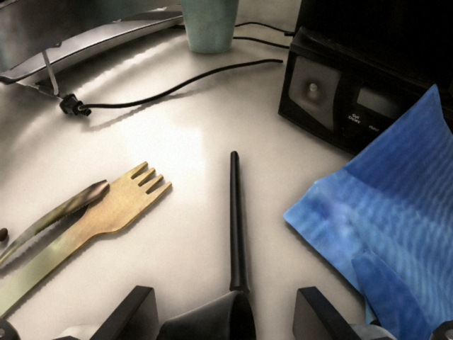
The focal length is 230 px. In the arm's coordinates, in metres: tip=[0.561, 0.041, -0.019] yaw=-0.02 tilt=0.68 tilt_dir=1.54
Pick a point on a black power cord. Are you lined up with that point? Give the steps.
Black power cord: pixel (76, 107)
Going straight down, the gripper lands at: (225, 310)
Error right in the picture: about -0.130 m
Error up in the picture: about 0.136 m
Picture right, in the arm's axes = (cos(yaw), sin(yaw)) = (cos(-0.02), sin(-0.02)) = (1.000, -0.020)
Picture up, in the arm's axes = (-sin(yaw), cos(yaw)) = (0.020, 1.000)
Move = error right * picture right + error up * picture up = -0.130 * (1.000, -0.020) + 0.136 * (0.020, 1.000) = (-0.127, 0.139) m
Target = tip + move = (0.561, 0.041) + (-0.127, 0.139) = (0.434, 0.180) m
Length of the move = sqrt((-0.127)^2 + 0.139^2) = 0.188 m
Lined up (within 0.02 m)? 0.188 >= 0.02, so no
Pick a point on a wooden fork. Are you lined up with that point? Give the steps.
Wooden fork: pixel (132, 200)
Going straight down, the gripper lands at: (225, 310)
Error right in the picture: about -0.049 m
Error up in the picture: about 0.051 m
Picture right, in the arm's axes = (cos(yaw), sin(yaw)) = (cos(-0.02), sin(-0.02)) = (1.000, -0.020)
Picture up, in the arm's axes = (-sin(yaw), cos(yaw)) = (0.020, 1.000)
Move = error right * picture right + error up * picture up = -0.049 * (1.000, -0.020) + 0.051 * (0.020, 1.000) = (-0.048, 0.052) m
Target = tip + move = (0.561, 0.041) + (-0.048, 0.052) = (0.513, 0.093) m
Length of the move = sqrt((-0.048)^2 + 0.052^2) = 0.071 m
Lined up (within 0.02 m)? 0.071 >= 0.02, so no
